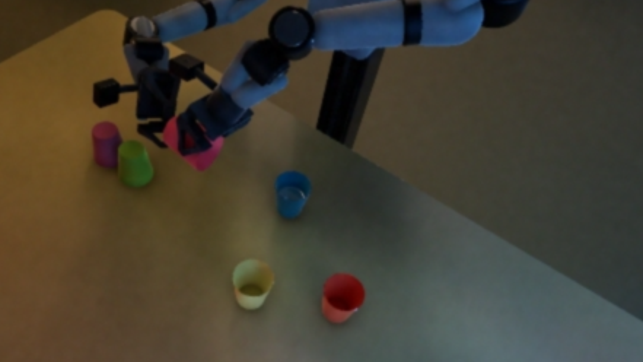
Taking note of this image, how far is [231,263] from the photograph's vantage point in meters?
1.060

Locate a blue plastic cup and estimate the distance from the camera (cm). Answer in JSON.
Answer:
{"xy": [295, 181], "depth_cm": 114.2}

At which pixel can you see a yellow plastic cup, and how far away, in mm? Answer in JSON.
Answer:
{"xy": [261, 279], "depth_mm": 1016}

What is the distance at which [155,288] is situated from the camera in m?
1.000

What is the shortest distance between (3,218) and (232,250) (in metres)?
0.472

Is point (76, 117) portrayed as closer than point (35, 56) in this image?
Yes

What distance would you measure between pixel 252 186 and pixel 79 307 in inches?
17.31

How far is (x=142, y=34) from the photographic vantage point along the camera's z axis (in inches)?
39.20

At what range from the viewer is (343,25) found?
2.422 feet

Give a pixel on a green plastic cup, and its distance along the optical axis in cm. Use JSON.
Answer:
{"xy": [130, 164], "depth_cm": 108.2}

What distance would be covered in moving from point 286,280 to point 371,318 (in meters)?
0.179

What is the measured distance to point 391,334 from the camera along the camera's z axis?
1028mm

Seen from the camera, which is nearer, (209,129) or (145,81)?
(209,129)

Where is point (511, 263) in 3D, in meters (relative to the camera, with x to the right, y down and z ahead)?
(0.397, 0.175, 1.175)

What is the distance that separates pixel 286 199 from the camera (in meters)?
1.078

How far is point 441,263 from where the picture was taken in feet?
3.757

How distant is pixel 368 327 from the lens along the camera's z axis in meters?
1.029

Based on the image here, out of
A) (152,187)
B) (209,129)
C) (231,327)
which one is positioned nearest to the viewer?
(209,129)

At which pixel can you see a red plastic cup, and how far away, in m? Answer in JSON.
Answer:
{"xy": [338, 299], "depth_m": 1.050}

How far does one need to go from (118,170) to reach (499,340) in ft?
2.775

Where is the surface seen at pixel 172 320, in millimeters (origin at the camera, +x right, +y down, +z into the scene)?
(-277, 260, 968)
